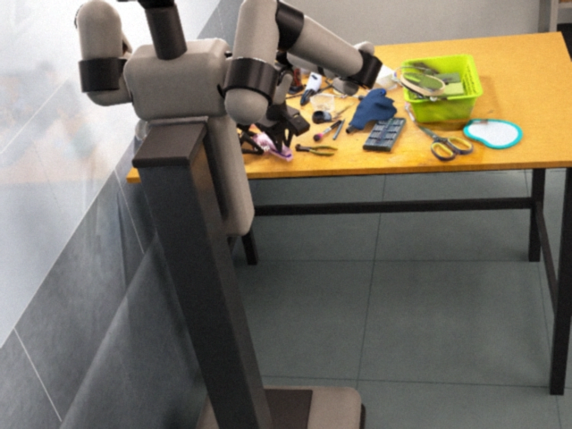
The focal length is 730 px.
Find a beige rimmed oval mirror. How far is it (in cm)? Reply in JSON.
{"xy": [420, 80], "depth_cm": 194.7}
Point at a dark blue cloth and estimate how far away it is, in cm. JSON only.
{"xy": [381, 103], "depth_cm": 196.1}
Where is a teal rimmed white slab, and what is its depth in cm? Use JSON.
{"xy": [506, 133], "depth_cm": 183.4}
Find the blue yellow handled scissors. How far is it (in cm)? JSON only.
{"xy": [450, 138], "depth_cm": 184.8}
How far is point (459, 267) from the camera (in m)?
2.781
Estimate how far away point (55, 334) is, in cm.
164.3
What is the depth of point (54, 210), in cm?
165.2
